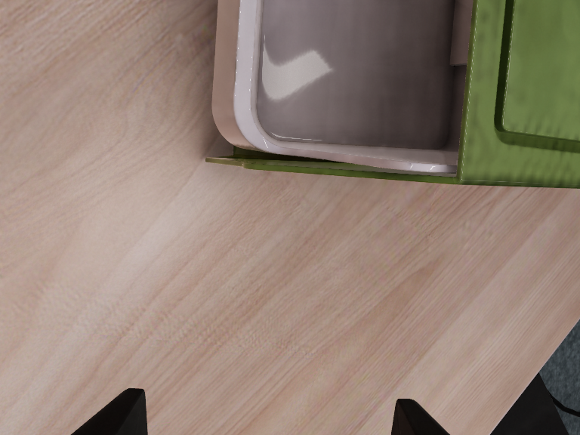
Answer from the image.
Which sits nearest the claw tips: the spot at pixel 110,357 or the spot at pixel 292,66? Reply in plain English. That would be the spot at pixel 110,357.
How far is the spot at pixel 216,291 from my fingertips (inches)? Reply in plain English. Estimated at 6.8 inches.
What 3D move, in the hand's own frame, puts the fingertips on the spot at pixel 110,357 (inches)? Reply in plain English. It's 2.7 inches left, 3.3 inches down and 4.9 inches forward.
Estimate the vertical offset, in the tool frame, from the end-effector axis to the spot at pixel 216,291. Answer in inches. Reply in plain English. The TCP, moving up or down in the tool frame to center on the spot at pixel 216,291, needs to go 2.8 inches down.
